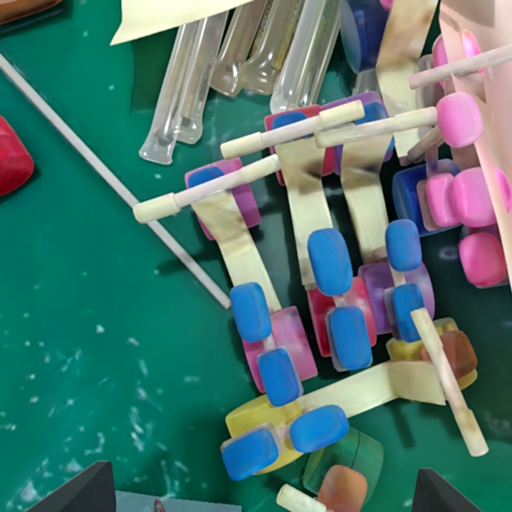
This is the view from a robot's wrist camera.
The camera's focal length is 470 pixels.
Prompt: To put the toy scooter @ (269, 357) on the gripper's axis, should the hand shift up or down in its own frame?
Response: down

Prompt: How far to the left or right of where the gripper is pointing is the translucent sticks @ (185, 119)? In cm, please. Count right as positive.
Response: -4.5

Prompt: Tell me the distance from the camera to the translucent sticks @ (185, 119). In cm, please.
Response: 23.0

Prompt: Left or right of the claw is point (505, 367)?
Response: right

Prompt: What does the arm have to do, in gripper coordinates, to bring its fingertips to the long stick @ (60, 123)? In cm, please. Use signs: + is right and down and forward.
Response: (-10.6, -6.6, 16.5)

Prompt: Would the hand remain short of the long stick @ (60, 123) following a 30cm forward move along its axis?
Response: No.

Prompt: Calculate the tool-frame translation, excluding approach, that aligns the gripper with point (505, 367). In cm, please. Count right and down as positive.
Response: (11.0, 4.5)

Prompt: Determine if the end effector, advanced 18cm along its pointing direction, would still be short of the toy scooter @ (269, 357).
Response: No.

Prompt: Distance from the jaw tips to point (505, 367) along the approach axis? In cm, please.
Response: 11.8

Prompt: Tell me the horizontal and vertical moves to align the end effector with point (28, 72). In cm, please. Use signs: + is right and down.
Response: (-12.5, -9.0)

